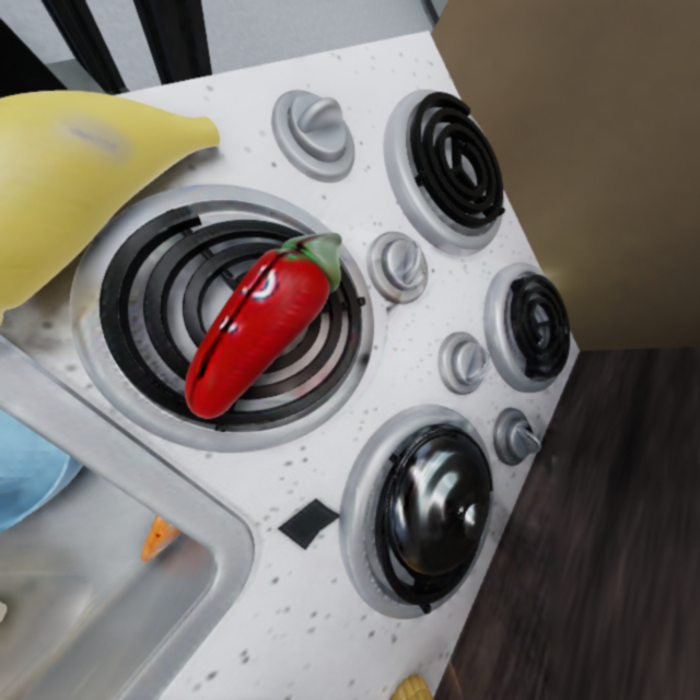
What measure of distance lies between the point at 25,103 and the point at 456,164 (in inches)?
9.30

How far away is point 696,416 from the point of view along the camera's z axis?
6.73 inches

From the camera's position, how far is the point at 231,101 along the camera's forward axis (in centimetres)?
11.5

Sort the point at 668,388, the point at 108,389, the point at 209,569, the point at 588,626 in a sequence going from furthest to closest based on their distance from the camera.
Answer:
the point at 668,388, the point at 588,626, the point at 209,569, the point at 108,389

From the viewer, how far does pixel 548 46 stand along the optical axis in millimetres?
156

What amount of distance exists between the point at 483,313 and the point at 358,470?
0.178m

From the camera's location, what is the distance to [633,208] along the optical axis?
177 millimetres

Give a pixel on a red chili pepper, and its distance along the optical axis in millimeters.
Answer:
(303,278), 75 millimeters

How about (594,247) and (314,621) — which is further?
(594,247)

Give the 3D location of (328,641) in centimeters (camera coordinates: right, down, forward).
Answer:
(-1.2, 16.9, 12.0)

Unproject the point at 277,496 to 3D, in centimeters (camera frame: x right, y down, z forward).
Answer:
(-4.0, 8.0, 11.3)

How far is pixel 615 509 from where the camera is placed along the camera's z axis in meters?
0.161

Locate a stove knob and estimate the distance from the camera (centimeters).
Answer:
(314, 123), 11.8 centimeters

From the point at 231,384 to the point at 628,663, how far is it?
26.2 centimetres

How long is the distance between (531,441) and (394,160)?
0.257 meters

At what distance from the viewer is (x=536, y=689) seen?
0.419ft

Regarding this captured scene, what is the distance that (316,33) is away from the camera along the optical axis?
2.517 ft

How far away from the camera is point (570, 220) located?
20.6cm

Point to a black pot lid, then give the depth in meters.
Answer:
(428, 491), 0.120 meters

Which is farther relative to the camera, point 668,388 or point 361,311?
point 668,388
